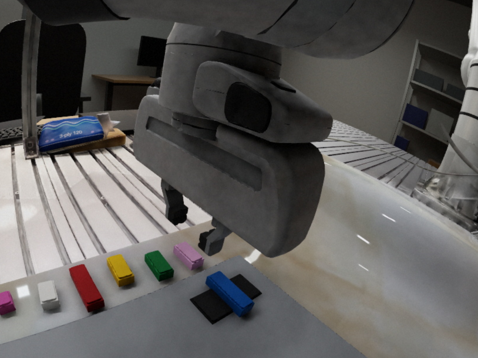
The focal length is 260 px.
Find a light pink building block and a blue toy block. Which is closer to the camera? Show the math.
Light pink building block: at (178, 249), depth ≈ 26.8 cm
Blue toy block: at (237, 297), depth ≈ 21.6 cm
Depths: 21.6 < 26.8
Answer: blue toy block
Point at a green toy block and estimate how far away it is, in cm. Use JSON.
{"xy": [161, 272], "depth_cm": 23.3}
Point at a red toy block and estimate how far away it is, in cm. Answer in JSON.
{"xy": [91, 291], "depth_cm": 19.5}
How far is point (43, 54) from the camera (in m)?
0.89
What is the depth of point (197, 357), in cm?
17.2
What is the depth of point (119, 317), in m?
0.19
